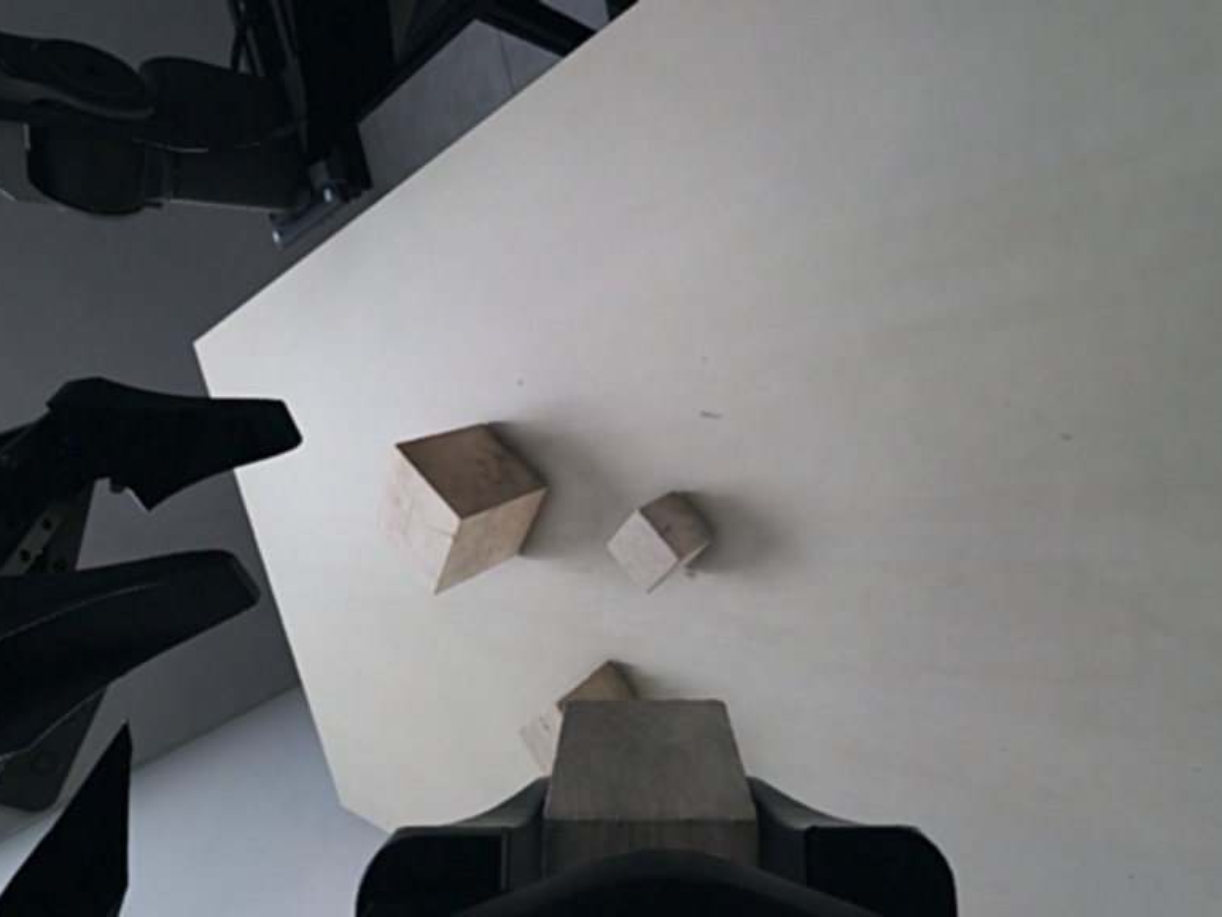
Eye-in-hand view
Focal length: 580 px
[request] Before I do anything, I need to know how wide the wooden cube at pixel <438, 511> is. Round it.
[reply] It's about 4 inches across.
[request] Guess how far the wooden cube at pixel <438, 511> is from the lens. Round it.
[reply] It's roughly 15 inches from the lens.
